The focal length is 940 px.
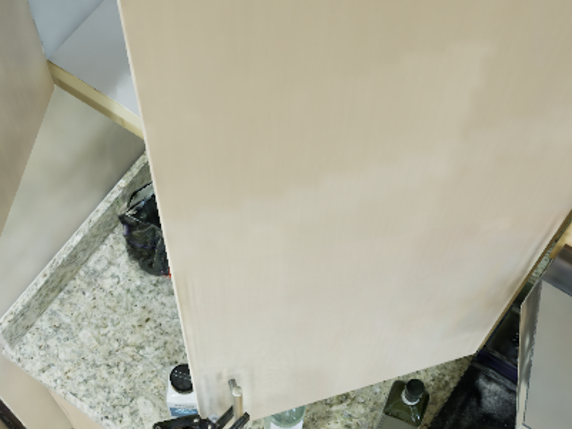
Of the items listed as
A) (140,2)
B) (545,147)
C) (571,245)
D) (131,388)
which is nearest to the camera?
(140,2)

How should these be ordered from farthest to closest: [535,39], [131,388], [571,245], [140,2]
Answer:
[131,388]
[571,245]
[535,39]
[140,2]

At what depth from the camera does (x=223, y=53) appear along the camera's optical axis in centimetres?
54.4

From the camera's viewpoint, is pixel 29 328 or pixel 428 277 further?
pixel 29 328

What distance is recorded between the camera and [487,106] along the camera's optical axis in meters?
0.705

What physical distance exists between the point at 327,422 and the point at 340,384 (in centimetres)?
65.0

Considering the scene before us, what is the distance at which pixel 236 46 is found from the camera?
21.34 inches

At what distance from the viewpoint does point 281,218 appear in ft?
2.492

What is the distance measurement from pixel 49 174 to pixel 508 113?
45.85 inches

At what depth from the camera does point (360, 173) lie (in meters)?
0.734

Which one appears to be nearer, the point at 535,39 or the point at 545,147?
the point at 535,39

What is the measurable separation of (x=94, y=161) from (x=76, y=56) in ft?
1.329

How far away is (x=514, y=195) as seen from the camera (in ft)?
2.874

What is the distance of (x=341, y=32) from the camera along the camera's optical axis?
56.4cm

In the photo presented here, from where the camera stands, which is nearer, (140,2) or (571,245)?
(140,2)

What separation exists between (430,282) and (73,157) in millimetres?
954

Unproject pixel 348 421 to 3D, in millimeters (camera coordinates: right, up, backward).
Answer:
(127, -418, -1893)

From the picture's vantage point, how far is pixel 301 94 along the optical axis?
609 mm

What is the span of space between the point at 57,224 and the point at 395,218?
1165 millimetres

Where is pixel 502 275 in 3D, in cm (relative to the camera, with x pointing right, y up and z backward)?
(24.4, -7.0, -107.5)

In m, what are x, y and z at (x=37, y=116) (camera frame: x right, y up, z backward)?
(-0.392, 0.156, -1.479)

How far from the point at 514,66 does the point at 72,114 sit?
3.778ft

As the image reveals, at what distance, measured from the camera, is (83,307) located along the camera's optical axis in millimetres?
1985
